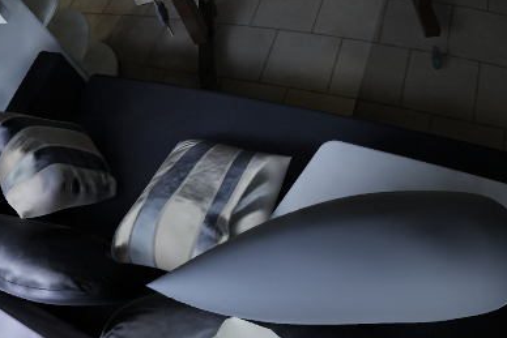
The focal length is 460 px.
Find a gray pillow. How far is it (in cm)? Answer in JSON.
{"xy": [441, 243], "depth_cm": 57.1}
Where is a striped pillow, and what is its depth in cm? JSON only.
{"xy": [39, 148], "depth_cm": 112.2}
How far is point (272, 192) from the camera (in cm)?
108.4
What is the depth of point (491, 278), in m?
0.578
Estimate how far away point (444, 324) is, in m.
1.065
